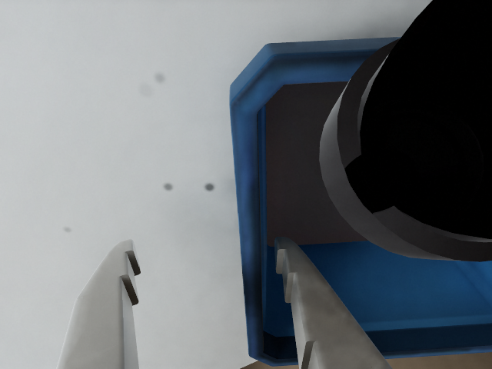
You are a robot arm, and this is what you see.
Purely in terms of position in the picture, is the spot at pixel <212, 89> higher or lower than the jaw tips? higher
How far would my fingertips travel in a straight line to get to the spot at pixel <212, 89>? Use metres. around 0.055 metres
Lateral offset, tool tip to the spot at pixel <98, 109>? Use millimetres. left 49 millimetres
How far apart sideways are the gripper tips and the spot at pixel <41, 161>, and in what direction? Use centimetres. left 7.9 centimetres
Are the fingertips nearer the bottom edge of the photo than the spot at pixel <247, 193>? yes
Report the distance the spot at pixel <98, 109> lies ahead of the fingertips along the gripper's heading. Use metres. around 0.036 metres
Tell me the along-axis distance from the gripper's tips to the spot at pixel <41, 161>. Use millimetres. around 34 millimetres
